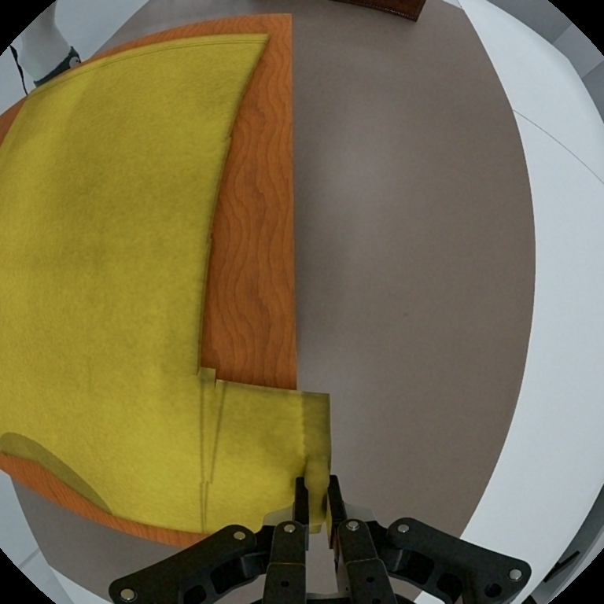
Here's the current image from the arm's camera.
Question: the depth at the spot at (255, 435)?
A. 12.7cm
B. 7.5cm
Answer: A

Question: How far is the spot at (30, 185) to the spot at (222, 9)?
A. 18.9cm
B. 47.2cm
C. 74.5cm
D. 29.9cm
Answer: B

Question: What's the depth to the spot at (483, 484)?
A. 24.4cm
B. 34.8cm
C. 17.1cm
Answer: A

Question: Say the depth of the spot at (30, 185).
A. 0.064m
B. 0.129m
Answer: B

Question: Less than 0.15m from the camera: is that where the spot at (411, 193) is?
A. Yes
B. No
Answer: B

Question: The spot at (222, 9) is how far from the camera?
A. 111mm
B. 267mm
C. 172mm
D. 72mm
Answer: B

